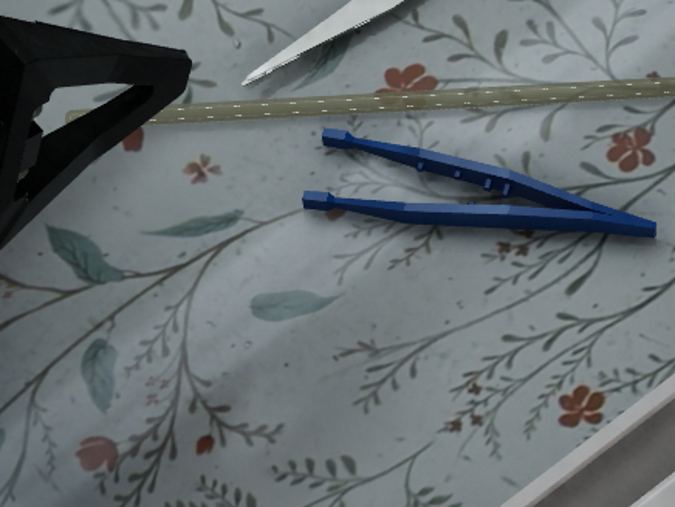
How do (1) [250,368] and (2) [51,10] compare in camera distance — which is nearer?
(1) [250,368]

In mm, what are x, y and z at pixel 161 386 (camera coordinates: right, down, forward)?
(-53, 40, 906)

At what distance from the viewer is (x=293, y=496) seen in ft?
2.904

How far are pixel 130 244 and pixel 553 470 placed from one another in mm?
263

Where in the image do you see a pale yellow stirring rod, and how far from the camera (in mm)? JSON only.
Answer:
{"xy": [674, 82], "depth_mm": 934}

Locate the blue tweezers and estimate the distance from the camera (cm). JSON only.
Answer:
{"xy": [564, 211], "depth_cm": 91.3}

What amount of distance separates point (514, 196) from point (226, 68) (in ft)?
0.336

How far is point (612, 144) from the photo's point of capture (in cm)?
93.3

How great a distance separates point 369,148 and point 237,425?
0.324 ft

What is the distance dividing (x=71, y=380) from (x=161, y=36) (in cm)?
12.3

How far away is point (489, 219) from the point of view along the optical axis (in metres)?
0.917

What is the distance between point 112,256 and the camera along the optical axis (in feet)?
3.045

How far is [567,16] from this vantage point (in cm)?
95.7

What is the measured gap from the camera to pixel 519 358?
0.901 meters

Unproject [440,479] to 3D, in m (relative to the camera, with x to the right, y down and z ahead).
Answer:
(0.030, 0.066, 0.884)

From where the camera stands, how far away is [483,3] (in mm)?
961

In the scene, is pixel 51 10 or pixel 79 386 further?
pixel 51 10

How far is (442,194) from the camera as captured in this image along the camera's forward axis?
92.9 centimetres
